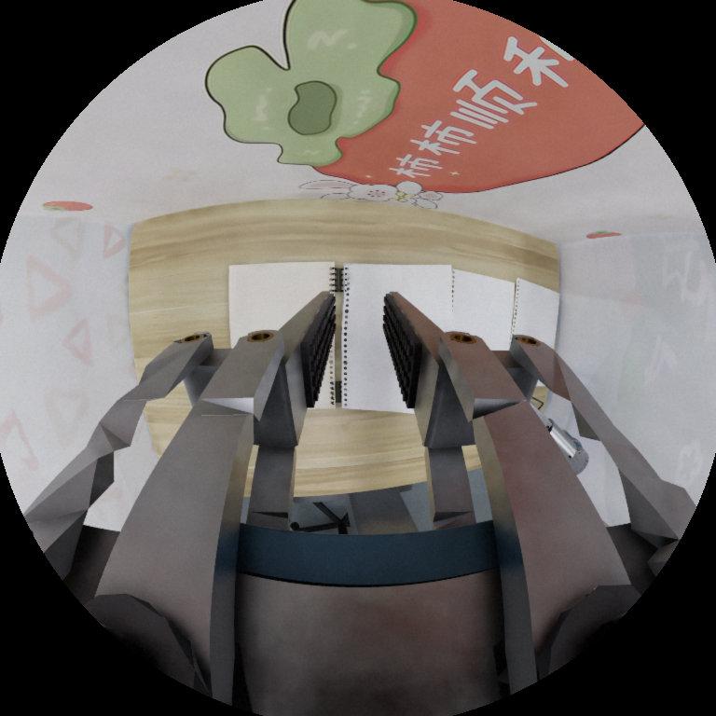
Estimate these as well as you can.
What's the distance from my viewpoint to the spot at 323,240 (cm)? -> 40.3
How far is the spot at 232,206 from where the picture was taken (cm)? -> 35.9
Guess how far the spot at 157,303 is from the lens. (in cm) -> 36.6
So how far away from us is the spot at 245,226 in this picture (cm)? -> 37.3
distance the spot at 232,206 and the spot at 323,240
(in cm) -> 18.2
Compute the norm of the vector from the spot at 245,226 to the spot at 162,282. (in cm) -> 19.0
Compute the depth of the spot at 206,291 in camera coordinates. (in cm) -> 38.3
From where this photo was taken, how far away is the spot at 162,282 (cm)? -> 36.1
